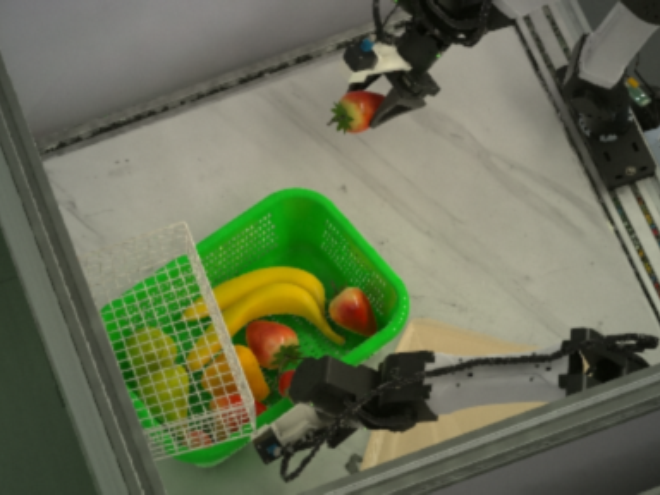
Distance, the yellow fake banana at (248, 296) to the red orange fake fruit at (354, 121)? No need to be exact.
0.3 meters.
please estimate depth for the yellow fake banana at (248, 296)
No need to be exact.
4.1 meters.
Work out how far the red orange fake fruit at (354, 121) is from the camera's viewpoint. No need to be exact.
4.1 meters.
